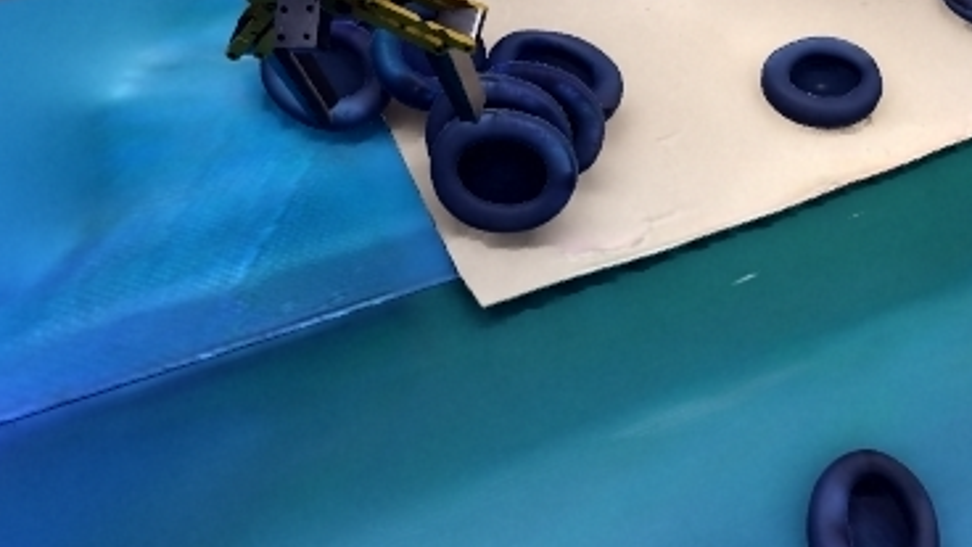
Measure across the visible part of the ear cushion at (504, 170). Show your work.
True size ≈ 9.8 cm
Endpoints: (430, 170), (577, 170)
Size in the image = 577 - 430 = 147 px
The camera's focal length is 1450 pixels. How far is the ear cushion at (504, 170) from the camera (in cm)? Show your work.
Distance from the camera = focal length × true size / size in the image = 1450 × 9.8 / 147 = 96.7 cm
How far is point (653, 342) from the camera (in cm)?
95.7
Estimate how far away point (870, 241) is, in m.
1.048
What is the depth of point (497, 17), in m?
1.127
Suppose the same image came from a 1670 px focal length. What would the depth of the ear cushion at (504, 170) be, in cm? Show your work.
Distance from the camera = focal length × true size / size in the image = 1670 × 9.8 / 147 = 111.3 cm
